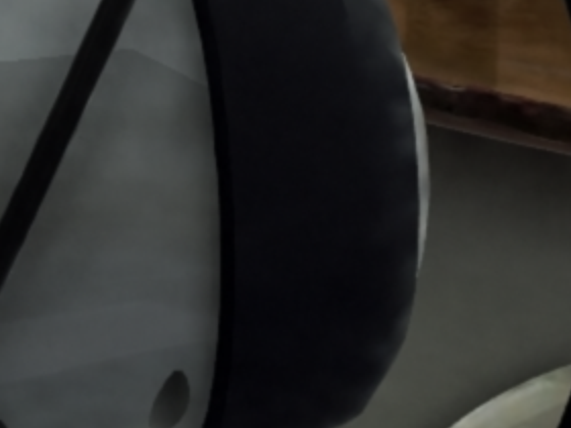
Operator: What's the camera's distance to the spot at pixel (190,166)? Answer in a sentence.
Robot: It's about 815 mm away.
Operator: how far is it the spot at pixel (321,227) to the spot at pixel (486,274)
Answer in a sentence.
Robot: That's roughly 684 mm.
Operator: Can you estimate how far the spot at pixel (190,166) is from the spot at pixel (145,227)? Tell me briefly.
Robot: 13 mm or so.
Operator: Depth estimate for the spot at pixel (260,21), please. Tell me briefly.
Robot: Estimated at 824 mm.
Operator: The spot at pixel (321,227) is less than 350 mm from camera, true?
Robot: nope
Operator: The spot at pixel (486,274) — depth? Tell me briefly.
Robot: 1502 mm, roughly.
